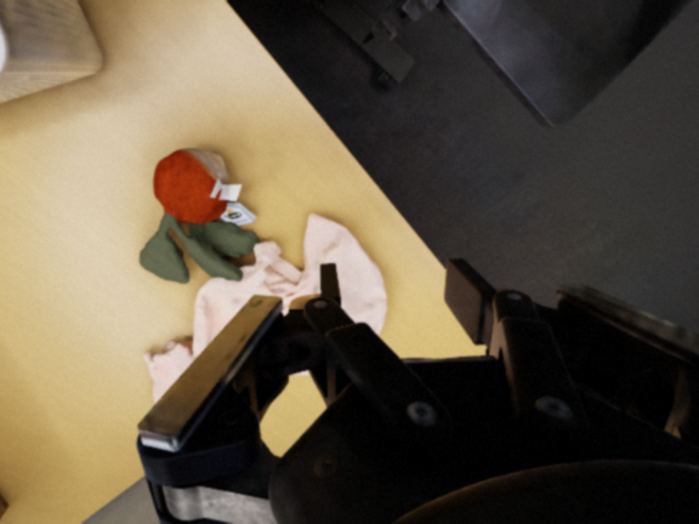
How far from the camera would you say the red radish plush located at x=204, y=186 is (centimeters)? Number only.
35.3
How far from the camera would you say the white storage container located at x=29, y=61 is (centimeters)? Number only.
24.1
Is the surface at x=419, y=429 more remote from the camera than the surface at x=509, y=300? Write 1 for yes and 0 for no.
0
